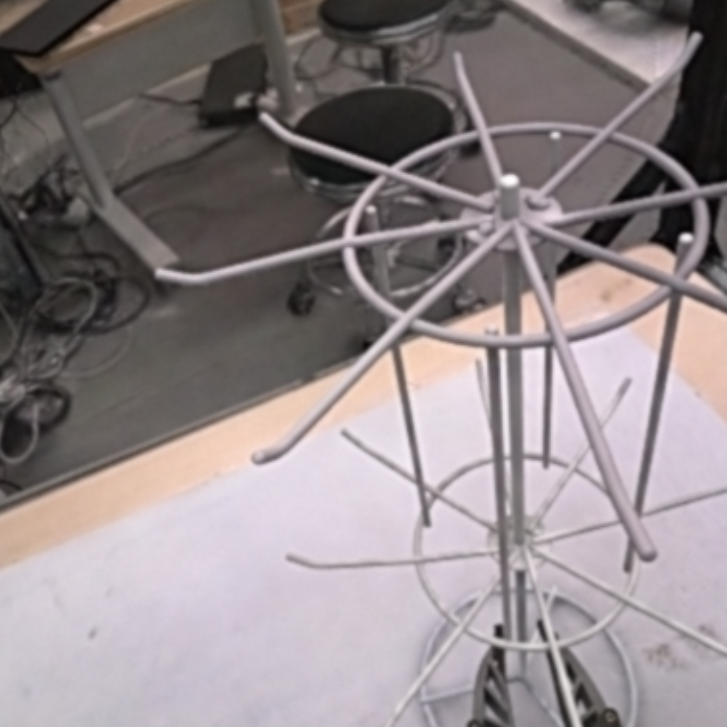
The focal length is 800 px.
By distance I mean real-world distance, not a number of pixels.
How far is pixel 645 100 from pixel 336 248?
114 millimetres

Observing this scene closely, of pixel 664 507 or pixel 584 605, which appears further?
pixel 584 605

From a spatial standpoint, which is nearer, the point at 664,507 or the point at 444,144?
the point at 444,144

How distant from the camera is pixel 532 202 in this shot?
9.25 inches

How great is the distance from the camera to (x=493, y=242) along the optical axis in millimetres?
226

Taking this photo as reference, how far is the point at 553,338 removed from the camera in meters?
0.198

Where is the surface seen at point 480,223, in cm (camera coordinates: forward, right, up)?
(23.3, 3.4, 4.1)

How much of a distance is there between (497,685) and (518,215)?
314 millimetres

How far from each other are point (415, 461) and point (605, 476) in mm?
188

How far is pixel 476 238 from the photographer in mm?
233

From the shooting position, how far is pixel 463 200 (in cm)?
24.2

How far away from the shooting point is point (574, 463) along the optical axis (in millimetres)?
402

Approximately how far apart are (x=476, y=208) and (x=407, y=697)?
20.9cm

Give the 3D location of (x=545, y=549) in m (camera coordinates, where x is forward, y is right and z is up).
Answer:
(0.378, 0.084, -0.085)

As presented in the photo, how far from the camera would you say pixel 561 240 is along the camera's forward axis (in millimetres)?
222

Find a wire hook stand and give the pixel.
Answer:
(492, 225)

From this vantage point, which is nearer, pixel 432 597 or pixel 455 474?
pixel 432 597

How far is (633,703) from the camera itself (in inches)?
20.39
